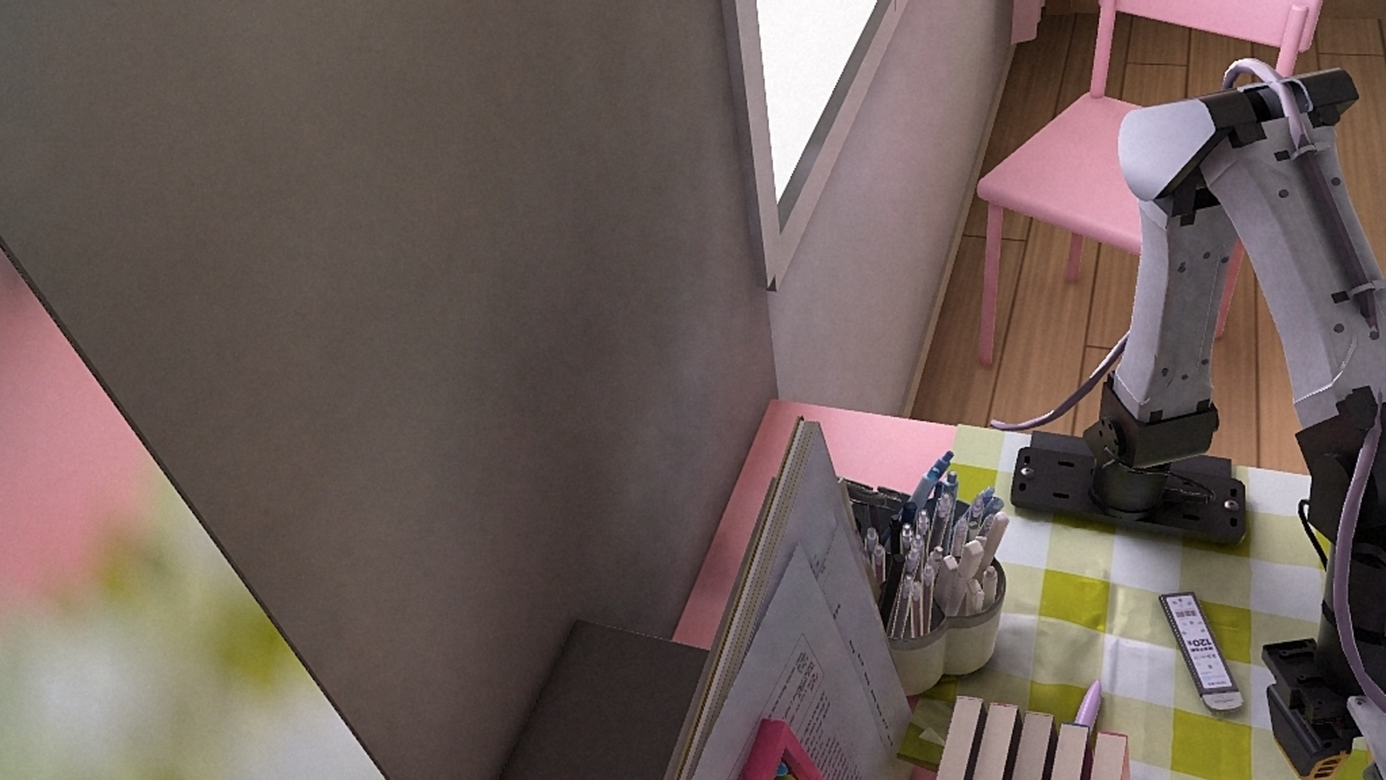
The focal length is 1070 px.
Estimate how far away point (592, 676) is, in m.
0.718
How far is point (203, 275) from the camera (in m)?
0.395
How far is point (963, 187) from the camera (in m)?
2.504
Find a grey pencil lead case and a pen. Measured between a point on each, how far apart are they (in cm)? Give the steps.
Grey pencil lead case: at (1209, 661), depth ~ 86.0 cm
Pen: at (960, 584), depth ~ 79.8 cm
Offset across the image ~ 22.9 cm
Depth offset = 86.0 - 79.8 = 6.2 cm
Total distance = sqrt(offset across the image**2 + depth offset**2) = sqrt(22.9**2 + 6.2**2) = 23.7 cm
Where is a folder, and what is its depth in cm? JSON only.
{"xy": [677, 761], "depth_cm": 58.3}
